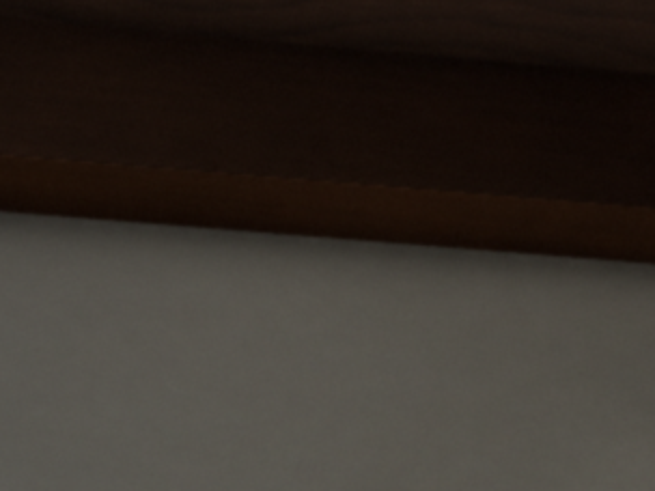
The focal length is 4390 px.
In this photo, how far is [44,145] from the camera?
45.9 centimetres

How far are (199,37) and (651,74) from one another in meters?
0.050

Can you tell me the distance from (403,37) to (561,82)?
18 mm

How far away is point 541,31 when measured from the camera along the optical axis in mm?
477

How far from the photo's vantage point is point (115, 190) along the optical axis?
1.512 ft

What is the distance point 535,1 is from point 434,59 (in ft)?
0.043

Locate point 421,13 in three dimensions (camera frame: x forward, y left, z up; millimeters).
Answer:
(475, -10, 25)

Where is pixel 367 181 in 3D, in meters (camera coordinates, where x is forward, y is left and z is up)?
(0.461, -0.004, 0.007)

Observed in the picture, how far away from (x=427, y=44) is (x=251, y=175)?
30mm

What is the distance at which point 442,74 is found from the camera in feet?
1.563

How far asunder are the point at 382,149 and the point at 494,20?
21 mm

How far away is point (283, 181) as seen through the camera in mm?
460

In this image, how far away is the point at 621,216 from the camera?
18.27 inches

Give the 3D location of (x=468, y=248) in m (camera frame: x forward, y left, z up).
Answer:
(0.467, -0.015, 0.000)

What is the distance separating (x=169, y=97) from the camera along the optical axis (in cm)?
46.8

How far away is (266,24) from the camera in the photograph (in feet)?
1.561

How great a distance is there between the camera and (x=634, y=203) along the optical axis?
1.521 ft

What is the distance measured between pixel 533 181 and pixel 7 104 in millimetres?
56
